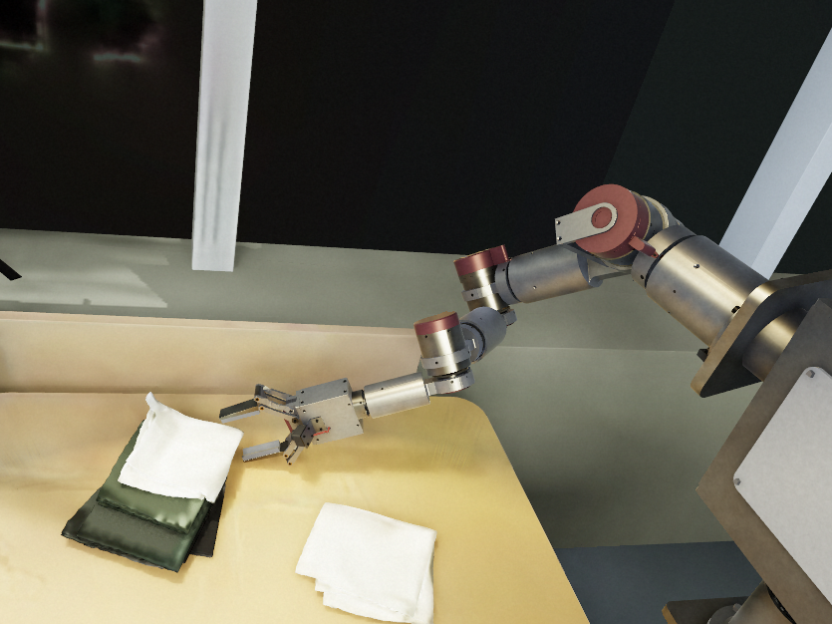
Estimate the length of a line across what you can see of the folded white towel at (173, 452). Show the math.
Actual size ≈ 13.6 cm
Opposite edges: (137, 438), (227, 473)
Size in pixels = √((227 - 137)² + (473 - 438)²) = 97 px
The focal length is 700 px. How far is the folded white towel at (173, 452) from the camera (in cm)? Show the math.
Depth = focal length · actual size / size in pixels = 700 · 13.6 / 97 = 98.1 cm
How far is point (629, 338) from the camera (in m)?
1.66
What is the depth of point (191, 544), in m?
0.95
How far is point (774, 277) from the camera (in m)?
2.09
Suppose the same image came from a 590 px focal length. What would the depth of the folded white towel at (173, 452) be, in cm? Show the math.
Depth = focal length · actual size / size in pixels = 590 · 13.6 / 97 = 82.7 cm
